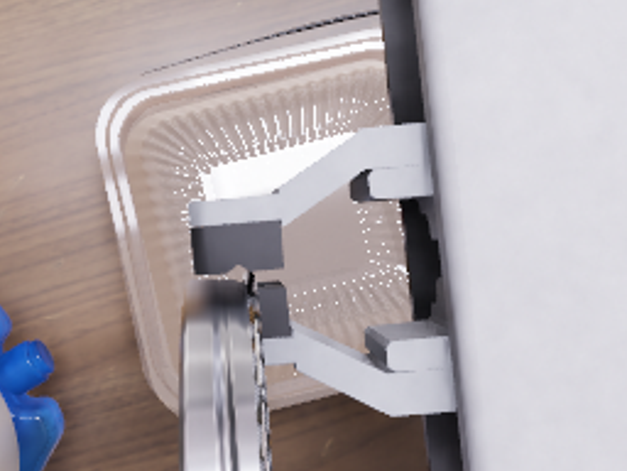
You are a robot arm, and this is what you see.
Looking through the camera, the jar lid at 214,442 is about 10.5cm away.
Looking through the camera, pixel 483,160 is about 12.9cm away.
Looking through the camera, pixel 611,187 is about 13.3cm away.
Looking through the camera, pixel 177,20 is about 31.3cm away.
Looking through the camera, pixel 23,148 is about 30.3cm away.
Looking through the camera, pixel 30,13 is about 30.3cm away.
In this image, the depth of pixel 478,172 is roughly 13.0cm.
